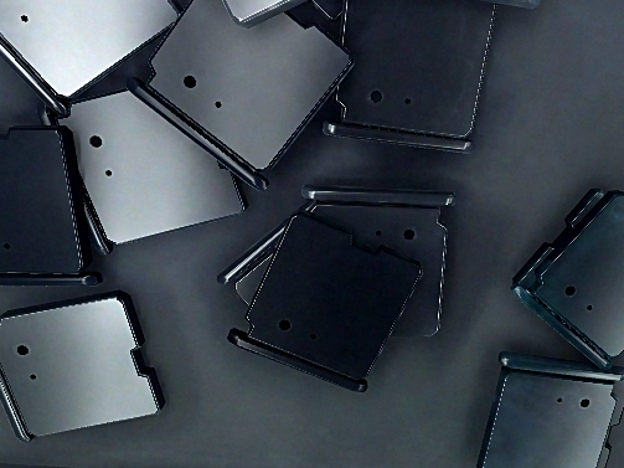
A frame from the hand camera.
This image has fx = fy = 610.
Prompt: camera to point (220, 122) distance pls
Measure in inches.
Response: 6.1 in.

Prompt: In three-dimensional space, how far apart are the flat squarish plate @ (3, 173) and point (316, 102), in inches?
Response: 3.1 in.

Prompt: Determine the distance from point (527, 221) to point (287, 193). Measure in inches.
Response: 2.7 in.

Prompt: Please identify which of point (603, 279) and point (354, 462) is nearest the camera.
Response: Point (603, 279).

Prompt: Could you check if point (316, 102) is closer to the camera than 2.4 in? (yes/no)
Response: No.

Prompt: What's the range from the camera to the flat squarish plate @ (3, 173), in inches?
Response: 6.5 in.

